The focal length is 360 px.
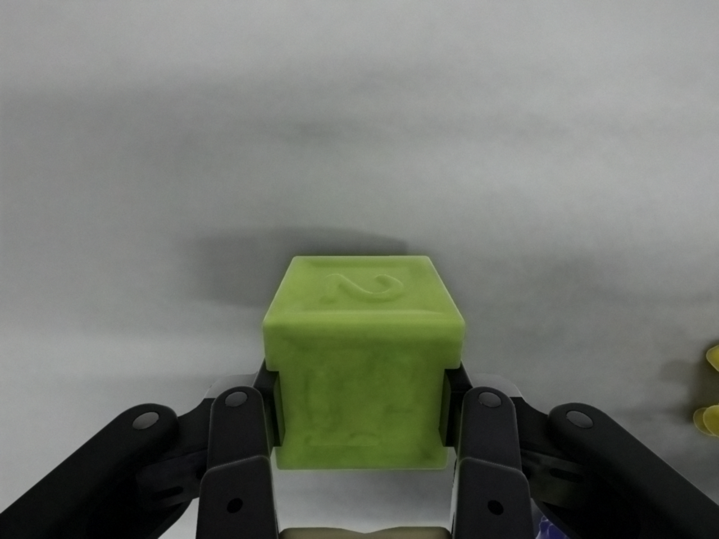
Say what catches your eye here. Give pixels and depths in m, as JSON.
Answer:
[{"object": "light green cube", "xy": [365, 337], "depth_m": 0.096}]

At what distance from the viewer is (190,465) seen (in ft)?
0.265

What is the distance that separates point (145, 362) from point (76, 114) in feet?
0.378

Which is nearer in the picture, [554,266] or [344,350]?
[344,350]

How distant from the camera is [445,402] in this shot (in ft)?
0.326

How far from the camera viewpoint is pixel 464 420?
80 mm

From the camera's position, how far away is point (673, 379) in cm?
18.3

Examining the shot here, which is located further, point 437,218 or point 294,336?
point 437,218

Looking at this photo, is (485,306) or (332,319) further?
(485,306)

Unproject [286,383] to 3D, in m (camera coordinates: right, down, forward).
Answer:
(-0.021, 0.032, 0.102)

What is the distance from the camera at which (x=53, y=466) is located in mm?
210

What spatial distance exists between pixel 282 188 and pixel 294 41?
5.3 cm

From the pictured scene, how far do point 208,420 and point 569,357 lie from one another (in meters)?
0.168

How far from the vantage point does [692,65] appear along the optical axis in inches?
5.20

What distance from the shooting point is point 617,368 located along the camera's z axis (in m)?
0.180

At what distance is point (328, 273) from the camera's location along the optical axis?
13.0cm

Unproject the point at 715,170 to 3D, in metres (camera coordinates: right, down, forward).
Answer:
(0.143, -0.040, 0.145)

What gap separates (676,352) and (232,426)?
0.207 meters
